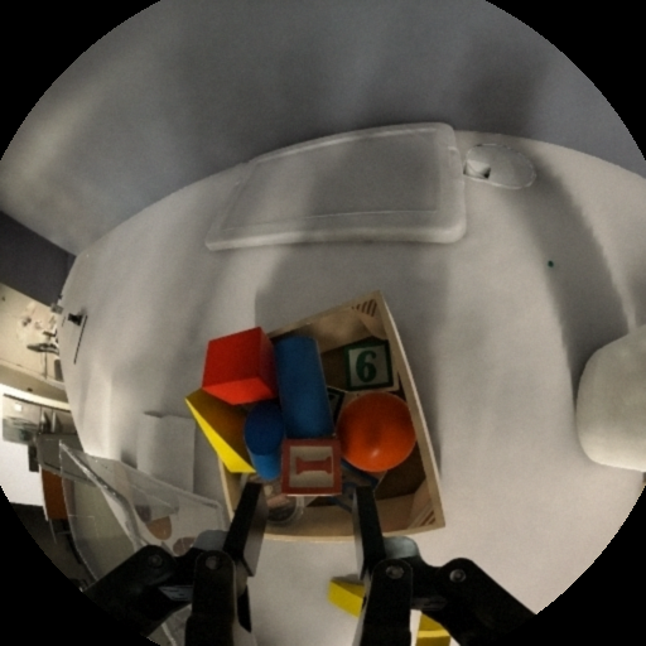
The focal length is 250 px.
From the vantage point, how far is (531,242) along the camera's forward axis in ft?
0.510

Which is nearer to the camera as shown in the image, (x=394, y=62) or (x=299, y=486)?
(x=299, y=486)

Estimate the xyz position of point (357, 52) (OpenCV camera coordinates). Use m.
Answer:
(0.040, -0.311, 0.161)

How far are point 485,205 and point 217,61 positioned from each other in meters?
0.390

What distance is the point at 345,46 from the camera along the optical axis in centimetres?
15.5

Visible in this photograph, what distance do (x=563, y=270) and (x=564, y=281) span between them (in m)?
0.011

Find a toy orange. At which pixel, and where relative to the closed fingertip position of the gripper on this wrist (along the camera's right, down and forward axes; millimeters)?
(358, 428), offset (25, -21, 31)

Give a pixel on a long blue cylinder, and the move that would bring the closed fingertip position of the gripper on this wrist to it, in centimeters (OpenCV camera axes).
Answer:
[312, 408], offset (0.0, -3.0, 3.9)

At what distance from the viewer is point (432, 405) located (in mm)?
157

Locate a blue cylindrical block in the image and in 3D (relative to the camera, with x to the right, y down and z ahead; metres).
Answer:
[266,442], at (-0.029, 0.062, 0.118)

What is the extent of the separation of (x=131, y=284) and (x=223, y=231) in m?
0.337

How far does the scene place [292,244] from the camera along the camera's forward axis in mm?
261

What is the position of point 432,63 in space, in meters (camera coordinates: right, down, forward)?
(0.122, -0.289, 0.148)

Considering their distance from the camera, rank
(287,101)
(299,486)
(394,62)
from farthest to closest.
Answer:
(287,101) > (394,62) > (299,486)

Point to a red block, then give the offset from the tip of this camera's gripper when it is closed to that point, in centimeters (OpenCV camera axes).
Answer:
(246, 357), offset (-3.6, -5.7, 4.2)

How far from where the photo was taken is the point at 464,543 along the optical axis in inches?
4.24

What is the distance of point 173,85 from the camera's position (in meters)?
0.215

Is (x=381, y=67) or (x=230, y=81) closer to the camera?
(x=381, y=67)

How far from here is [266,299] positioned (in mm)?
249

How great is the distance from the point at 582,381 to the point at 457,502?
0.412 ft

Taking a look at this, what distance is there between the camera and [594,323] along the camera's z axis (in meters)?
0.113

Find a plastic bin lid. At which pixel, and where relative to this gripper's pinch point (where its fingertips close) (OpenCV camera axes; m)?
(284, 199), offset (-0.042, -0.229, 0.191)
